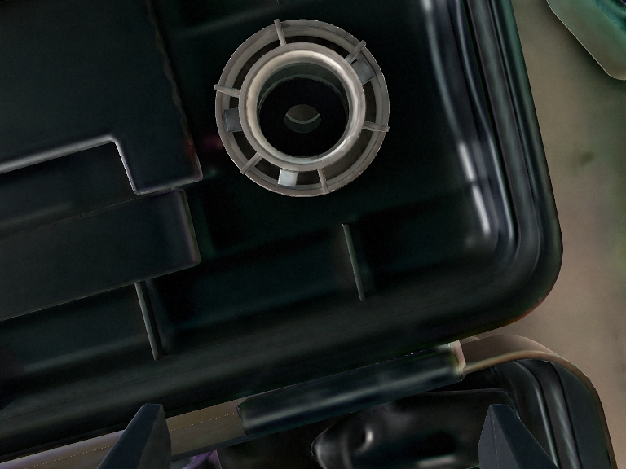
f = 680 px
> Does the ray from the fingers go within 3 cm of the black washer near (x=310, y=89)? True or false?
true
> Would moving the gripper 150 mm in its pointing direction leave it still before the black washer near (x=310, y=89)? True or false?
false
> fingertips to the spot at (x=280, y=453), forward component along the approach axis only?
Estimated 7.3 cm.
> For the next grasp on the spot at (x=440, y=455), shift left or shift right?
Right, no doubt.
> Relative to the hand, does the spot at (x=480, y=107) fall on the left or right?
Right.
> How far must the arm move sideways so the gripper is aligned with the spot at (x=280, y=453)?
From here, 1.4 cm to the left.
